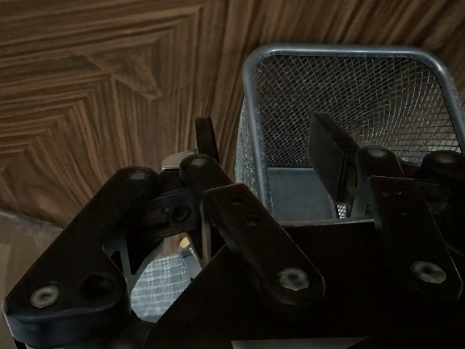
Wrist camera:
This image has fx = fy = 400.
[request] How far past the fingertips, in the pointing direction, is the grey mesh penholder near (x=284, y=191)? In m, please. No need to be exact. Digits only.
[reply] 0.07
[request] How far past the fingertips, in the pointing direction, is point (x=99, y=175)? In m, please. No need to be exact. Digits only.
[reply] 0.09
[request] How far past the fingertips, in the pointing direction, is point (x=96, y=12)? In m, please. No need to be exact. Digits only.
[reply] 0.02
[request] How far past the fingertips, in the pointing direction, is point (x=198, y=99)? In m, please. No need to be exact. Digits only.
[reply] 0.05
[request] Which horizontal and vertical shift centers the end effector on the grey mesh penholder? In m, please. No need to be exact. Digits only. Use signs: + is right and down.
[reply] +0.04, +0.07
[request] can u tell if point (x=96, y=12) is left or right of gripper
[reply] left
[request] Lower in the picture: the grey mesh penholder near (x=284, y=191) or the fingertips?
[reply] the grey mesh penholder near (x=284, y=191)
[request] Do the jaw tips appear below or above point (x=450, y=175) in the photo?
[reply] above
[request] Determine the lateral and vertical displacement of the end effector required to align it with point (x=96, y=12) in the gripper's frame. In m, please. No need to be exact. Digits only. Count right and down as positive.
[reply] -0.07, -0.05
